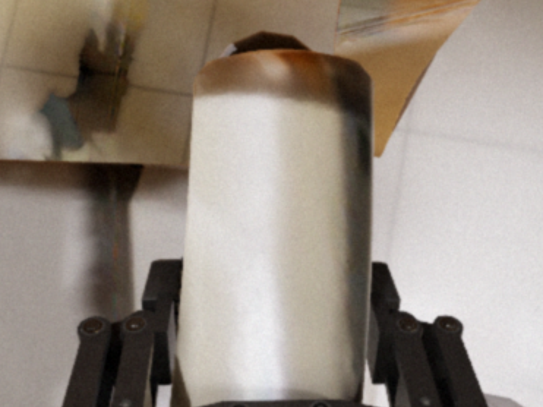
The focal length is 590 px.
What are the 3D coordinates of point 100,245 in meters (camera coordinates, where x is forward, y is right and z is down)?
(0.360, -0.103, 0.025)

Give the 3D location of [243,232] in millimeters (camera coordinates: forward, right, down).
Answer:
(141, -7, 7)

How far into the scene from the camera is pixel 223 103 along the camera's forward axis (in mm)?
145

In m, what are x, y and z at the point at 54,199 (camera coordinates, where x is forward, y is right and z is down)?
(0.366, -0.133, -0.003)

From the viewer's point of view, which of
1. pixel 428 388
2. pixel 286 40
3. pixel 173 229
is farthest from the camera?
pixel 173 229

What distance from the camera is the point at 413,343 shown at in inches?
5.70

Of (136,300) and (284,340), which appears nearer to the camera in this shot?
(284,340)

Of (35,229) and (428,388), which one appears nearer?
(428,388)

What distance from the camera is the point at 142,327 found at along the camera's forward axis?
0.14 m

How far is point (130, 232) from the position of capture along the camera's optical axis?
1.175 feet

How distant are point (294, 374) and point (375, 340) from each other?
1.01 inches

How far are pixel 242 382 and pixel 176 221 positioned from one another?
8.80 inches

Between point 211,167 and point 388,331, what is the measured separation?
0.195ft

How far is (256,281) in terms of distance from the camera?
0.14 m

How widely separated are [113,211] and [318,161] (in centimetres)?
24.5

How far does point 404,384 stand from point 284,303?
32mm

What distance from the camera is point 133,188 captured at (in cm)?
35.9

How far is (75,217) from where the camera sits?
14.30 inches

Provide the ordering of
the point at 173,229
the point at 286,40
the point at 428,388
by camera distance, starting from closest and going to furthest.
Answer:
the point at 428,388 < the point at 286,40 < the point at 173,229

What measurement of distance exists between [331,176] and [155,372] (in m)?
0.07

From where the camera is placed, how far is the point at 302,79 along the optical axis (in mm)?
142

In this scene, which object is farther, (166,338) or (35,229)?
(35,229)

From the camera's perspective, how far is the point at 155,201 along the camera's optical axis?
357mm
